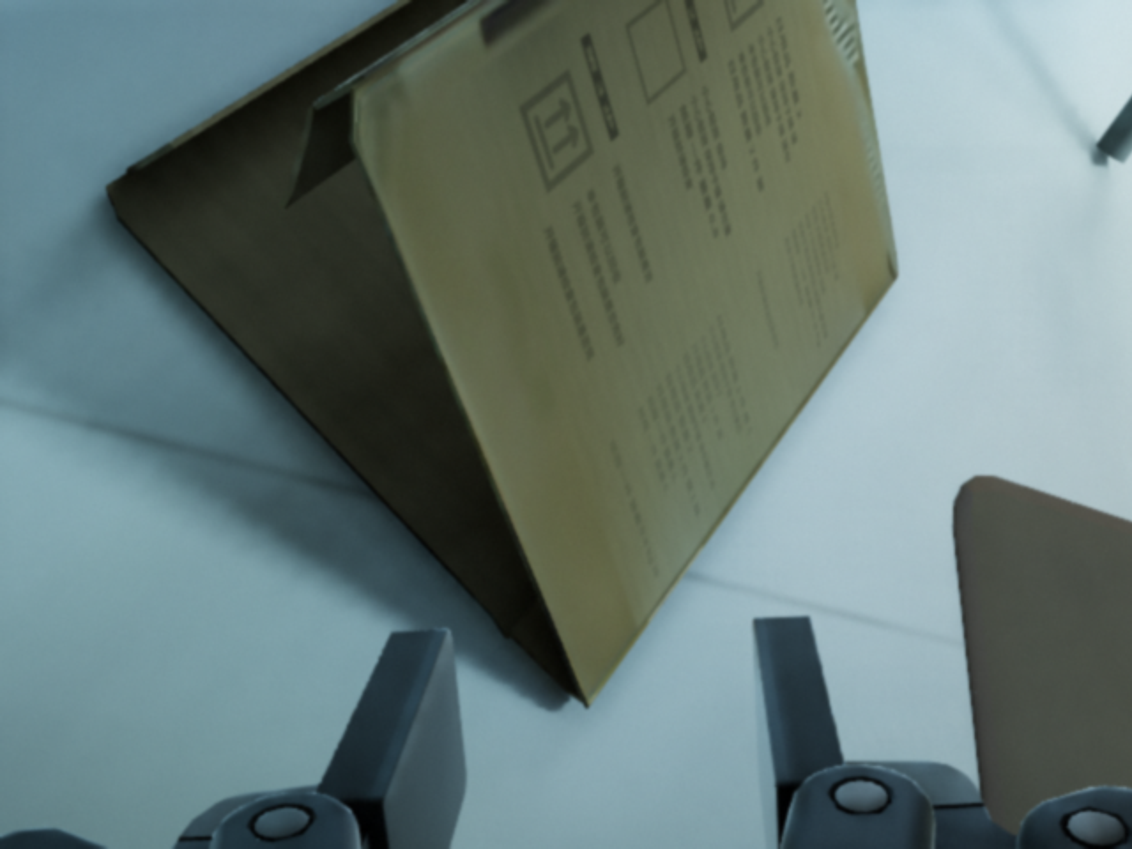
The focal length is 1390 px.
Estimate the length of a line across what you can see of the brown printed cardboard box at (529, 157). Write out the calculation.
Physical span: about 20.8 cm
Opposite edges: (389, 5), (785, 433)
Span in pixels = sqrt((785 - 389)^2 + (433 - 5)^2) = 583 px
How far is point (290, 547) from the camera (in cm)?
39.7
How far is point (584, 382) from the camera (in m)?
0.41
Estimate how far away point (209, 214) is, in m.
0.41
